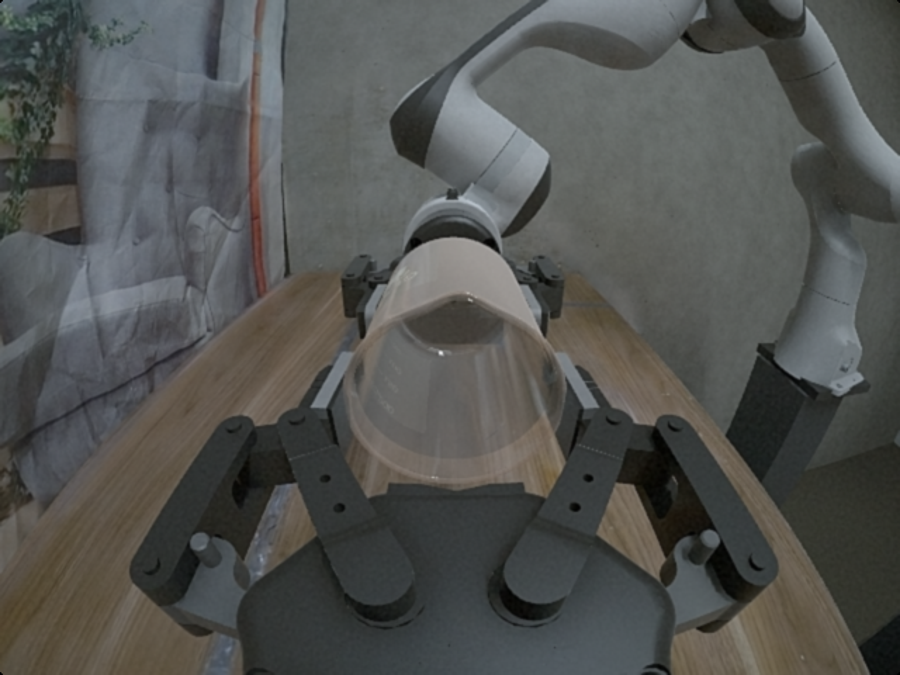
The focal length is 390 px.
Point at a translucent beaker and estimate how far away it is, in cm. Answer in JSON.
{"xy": [442, 360], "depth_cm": 21.1}
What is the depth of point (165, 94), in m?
0.370
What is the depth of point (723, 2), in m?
0.230
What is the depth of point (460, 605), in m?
0.056
